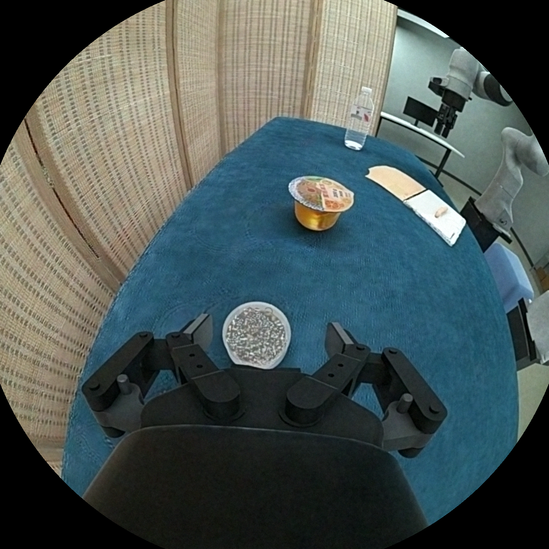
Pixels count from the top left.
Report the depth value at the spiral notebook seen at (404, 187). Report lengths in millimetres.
approximately 430 millimetres
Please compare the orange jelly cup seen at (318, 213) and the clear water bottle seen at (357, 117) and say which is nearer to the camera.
the orange jelly cup
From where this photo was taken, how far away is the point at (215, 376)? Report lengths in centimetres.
approximately 6.1 centimetres
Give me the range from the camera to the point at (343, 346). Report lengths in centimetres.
approximately 10.7 centimetres
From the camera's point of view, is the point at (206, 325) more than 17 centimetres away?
nope
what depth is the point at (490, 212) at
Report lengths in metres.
approximately 0.413 metres
